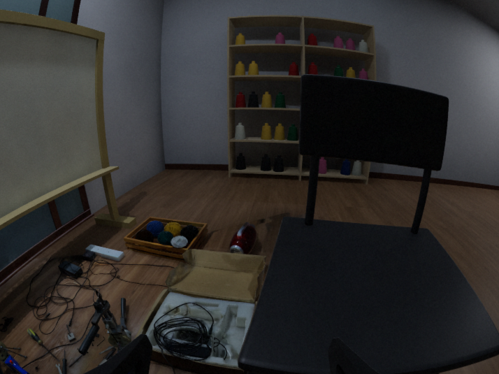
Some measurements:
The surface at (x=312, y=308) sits 24 centimetres from the gripper's fingertips.
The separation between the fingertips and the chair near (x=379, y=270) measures 37 centimetres.
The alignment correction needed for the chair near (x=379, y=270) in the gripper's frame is 26 centimetres right and 14 centimetres down.
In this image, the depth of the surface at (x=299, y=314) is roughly 29 centimetres.
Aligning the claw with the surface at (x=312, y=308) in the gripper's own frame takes 10 centimetres right and 15 centimetres down.
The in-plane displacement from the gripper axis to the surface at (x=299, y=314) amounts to 8 centimetres right and 15 centimetres down.
